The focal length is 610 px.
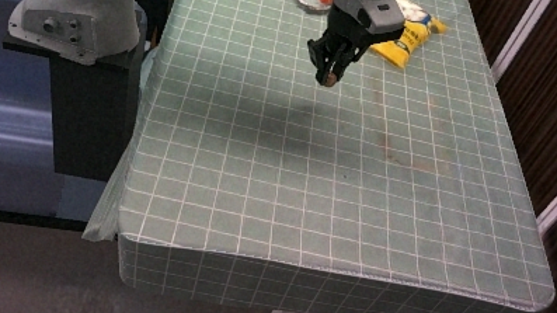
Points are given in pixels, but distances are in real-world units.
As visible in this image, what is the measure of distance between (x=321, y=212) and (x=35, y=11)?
0.59 meters

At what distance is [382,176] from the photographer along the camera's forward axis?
106.1 cm

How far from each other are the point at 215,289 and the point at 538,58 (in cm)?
120.1

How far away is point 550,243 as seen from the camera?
1388 mm

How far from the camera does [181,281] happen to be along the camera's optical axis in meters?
0.95

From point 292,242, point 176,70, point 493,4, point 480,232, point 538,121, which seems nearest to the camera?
point 292,242

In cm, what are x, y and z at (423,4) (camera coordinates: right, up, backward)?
(35.6, 37.3, -148.2)

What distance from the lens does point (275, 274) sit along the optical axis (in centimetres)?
92.9

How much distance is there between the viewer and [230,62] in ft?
3.84

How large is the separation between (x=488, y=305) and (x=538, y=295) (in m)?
0.09

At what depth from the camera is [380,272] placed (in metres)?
0.93

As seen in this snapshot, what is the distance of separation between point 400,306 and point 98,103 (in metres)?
0.66

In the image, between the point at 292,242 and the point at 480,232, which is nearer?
the point at 292,242

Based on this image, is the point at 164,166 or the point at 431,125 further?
the point at 431,125

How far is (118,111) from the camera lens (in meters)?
1.18

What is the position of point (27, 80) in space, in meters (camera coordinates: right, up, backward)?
(-0.573, 0.174, -1.404)

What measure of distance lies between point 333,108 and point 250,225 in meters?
0.33

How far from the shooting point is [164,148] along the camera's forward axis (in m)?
0.99

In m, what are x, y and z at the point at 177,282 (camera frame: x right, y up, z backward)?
(-0.156, -0.195, -0.956)

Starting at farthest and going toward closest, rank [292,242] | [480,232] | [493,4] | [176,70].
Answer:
[493,4], [176,70], [480,232], [292,242]

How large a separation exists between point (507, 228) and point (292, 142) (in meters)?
0.40

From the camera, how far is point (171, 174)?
0.96 m

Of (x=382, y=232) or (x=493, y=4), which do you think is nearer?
(x=382, y=232)
